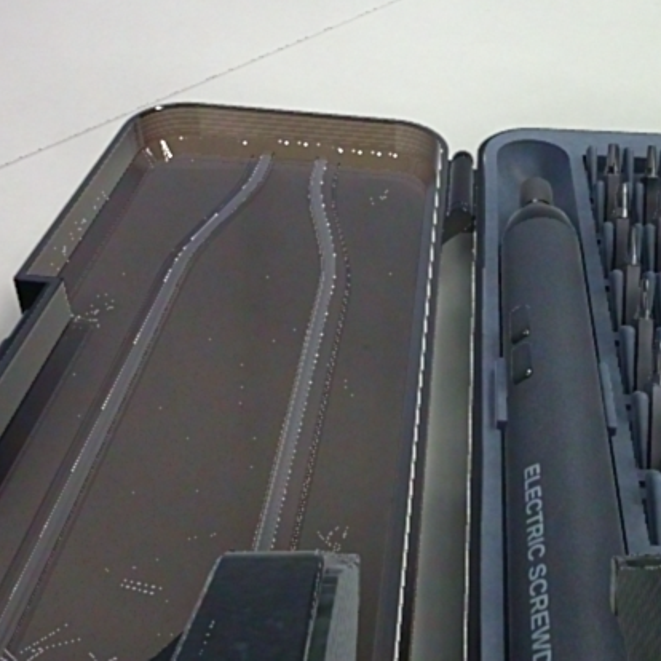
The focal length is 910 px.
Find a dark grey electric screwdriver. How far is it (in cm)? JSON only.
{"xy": [546, 438], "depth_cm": 13.6}
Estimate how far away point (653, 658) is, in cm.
7.7
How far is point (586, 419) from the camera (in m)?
0.140
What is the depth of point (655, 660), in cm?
7.6
